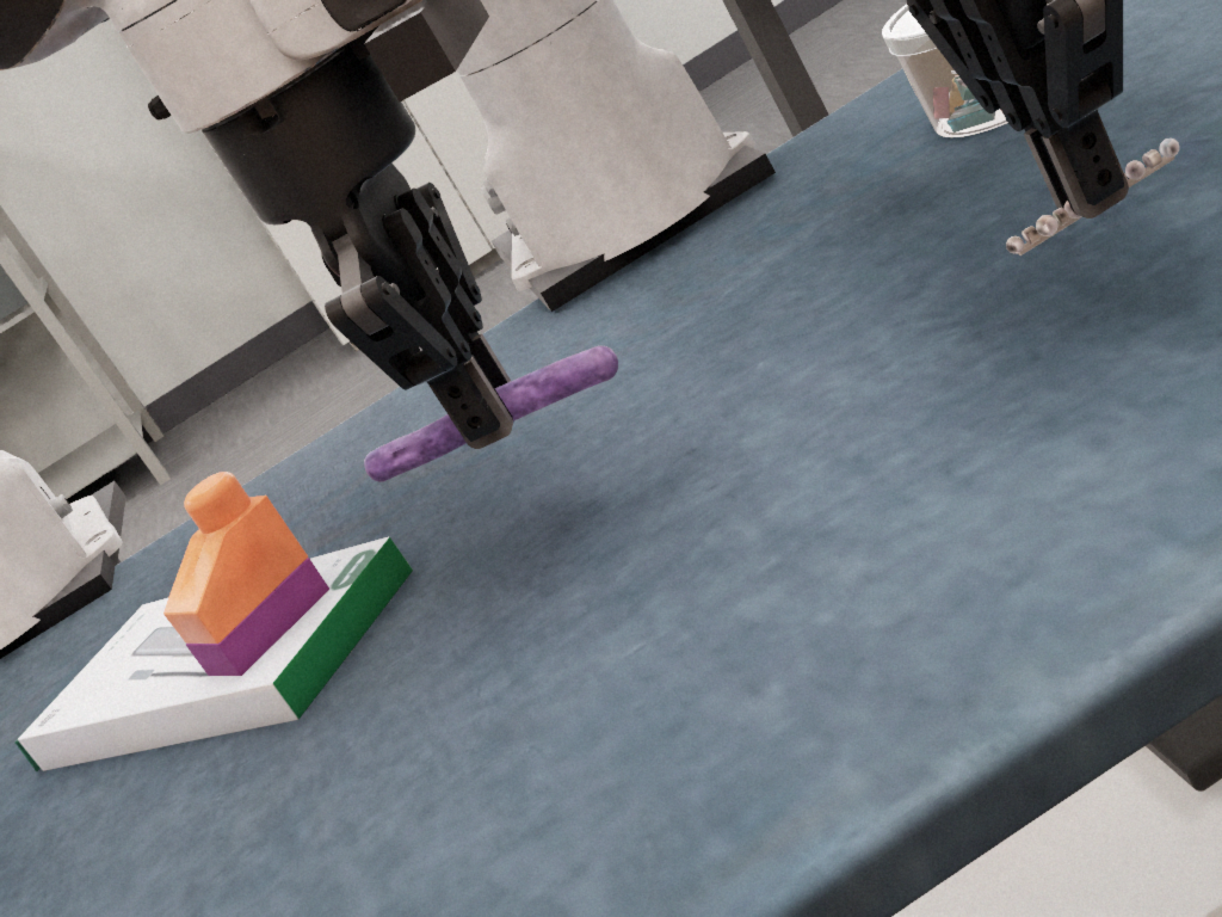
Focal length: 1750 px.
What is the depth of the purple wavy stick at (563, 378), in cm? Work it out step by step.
Actual size ~ 5.4 cm
Endpoints: (504, 404), (616, 356)
Apparent size = sqrt((616 - 504)**2 + (404 - 356)**2) = 122 px
Distance from the camera = focal length * actual size / apparent size = 1750 * 5.4 / 122 = 77.5 cm
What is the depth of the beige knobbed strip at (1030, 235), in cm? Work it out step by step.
Actual size ~ 2.9 cm
Endpoints: (1008, 250), (1072, 210)
Apparent size = sqrt((1072 - 1008)**2 + (250 - 210)**2) = 75 px
Distance from the camera = focal length * actual size / apparent size = 1750 * 2.9 / 75 = 67.7 cm
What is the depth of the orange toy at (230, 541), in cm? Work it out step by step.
Actual size ~ 6.8 cm
Endpoints: (165, 605), (271, 502)
Apparent size = sqrt((271 - 165)**2 + (605 - 502)**2) = 148 px
Distance from the camera = focal length * actual size / apparent size = 1750 * 6.8 / 148 = 80.4 cm
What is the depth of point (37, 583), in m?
1.113
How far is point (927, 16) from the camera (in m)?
0.695
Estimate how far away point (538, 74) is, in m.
1.087
